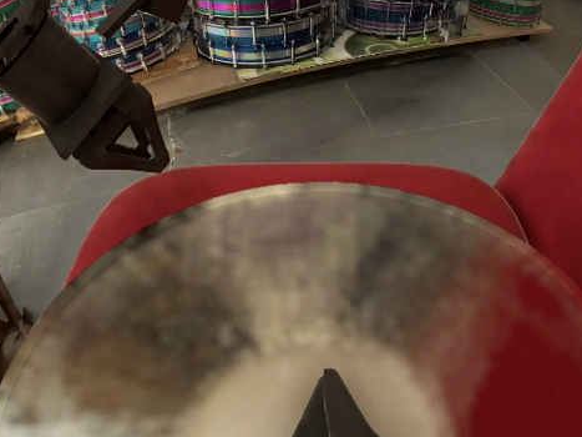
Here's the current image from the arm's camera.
How far away from the viewer does the green patterned sheet at 349,39 sit in centimeters? -> 135.8 centimetres.
I'd like to know which is nearer the camera: the point at 221,119 or the dark brown frame stand at 0,337. -> The dark brown frame stand at 0,337.
Relative to the camera, is the point at 440,309 nearer than the point at 530,134? Write 1 for yes and 0 for no. -> 1
What depth does the camera see the point at 555,270 at in centimeters? -> 20.4 centimetres.
